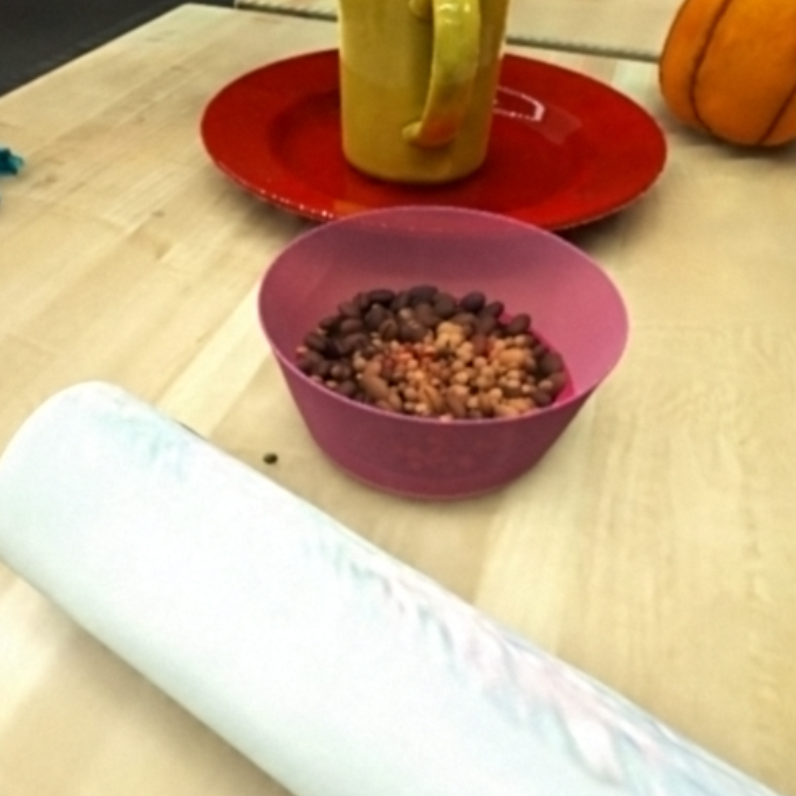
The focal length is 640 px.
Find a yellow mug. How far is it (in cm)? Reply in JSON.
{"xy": [442, 91], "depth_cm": 27.8}
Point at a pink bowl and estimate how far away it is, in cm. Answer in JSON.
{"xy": [505, 246], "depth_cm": 24.9}
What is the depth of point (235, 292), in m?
0.293
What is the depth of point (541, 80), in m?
0.424
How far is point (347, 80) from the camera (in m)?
0.331
